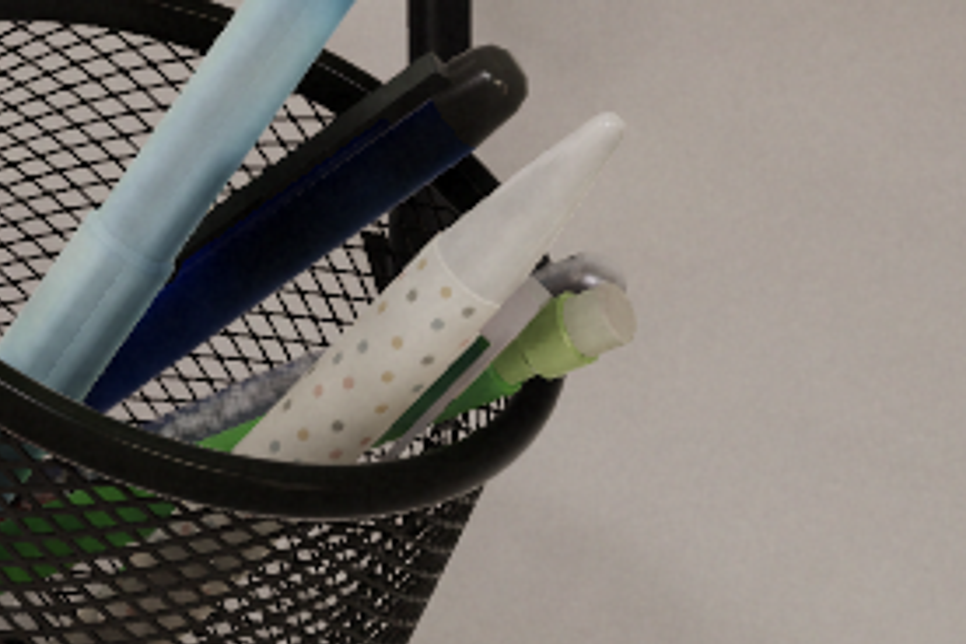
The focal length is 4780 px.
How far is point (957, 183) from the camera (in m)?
0.789
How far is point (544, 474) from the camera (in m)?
0.693
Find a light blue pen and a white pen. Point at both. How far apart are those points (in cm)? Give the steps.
Light blue pen: pixel (229, 110), depth ≈ 52.1 cm
White pen: pixel (502, 236), depth ≈ 49.9 cm
Offset in the image plane ≈ 3.1 cm
Depth offset = 52.1 − 49.9 = 2.2 cm
Straight-line distance = √(offset in the image plane² + depth offset²) = √(3.1² + 2.2²) = 3.8 cm
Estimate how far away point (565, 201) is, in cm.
49.6
